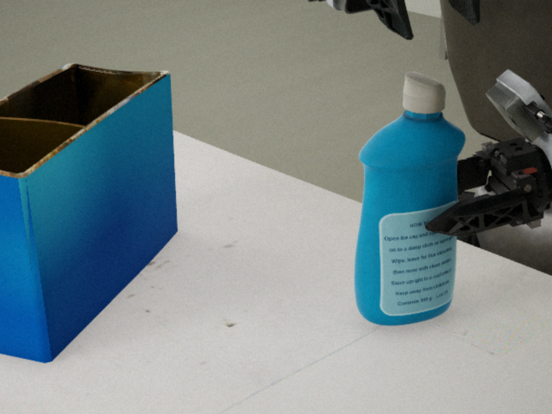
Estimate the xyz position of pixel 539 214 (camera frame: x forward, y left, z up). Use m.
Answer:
(0.824, -0.205, -0.006)

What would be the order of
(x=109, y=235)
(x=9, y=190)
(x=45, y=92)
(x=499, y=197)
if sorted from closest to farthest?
(x=9, y=190)
(x=499, y=197)
(x=109, y=235)
(x=45, y=92)

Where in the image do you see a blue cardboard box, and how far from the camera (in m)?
(17, 286), 0.803 m

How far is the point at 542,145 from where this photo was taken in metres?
0.842

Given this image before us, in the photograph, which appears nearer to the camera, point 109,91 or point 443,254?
point 443,254

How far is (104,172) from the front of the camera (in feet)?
2.884

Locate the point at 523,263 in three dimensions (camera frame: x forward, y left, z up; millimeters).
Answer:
(1064, -248, -57)

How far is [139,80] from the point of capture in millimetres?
986

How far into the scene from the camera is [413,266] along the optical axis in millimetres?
835

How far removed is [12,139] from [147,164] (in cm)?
13.2

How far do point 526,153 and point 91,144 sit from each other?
1.135 ft

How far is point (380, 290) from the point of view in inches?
33.05

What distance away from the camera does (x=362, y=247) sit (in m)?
0.838

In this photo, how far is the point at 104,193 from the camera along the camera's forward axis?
883 mm

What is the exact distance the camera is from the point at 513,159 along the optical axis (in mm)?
827

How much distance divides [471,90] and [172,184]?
0.302 metres

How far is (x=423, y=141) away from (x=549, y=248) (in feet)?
0.989

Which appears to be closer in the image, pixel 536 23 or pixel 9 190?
pixel 9 190

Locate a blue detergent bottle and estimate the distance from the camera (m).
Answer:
(406, 162), 0.796 m
